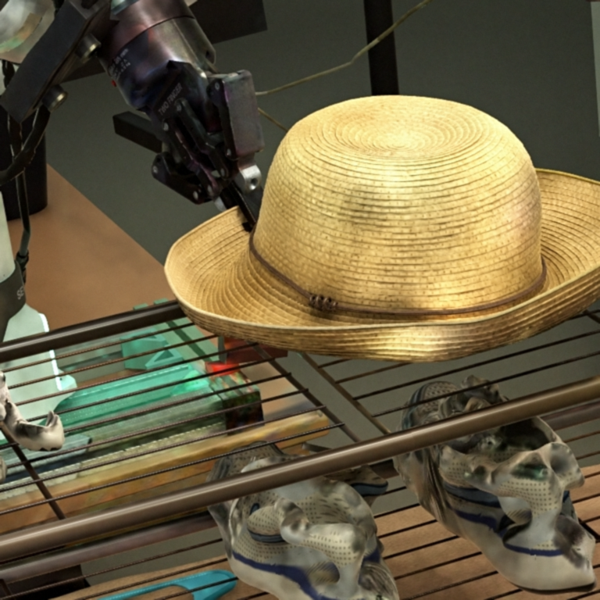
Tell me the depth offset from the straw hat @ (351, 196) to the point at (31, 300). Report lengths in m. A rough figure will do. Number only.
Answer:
1.1
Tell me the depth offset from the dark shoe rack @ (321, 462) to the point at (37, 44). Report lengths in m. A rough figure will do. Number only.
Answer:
0.2
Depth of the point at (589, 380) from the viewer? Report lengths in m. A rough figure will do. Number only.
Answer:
1.3
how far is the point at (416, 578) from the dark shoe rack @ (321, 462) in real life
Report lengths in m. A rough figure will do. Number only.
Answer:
0.5
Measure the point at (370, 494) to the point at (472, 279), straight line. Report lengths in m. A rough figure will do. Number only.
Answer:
0.2
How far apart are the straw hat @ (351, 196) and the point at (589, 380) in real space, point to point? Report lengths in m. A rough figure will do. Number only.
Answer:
0.2
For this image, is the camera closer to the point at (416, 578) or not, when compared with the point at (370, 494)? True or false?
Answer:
False
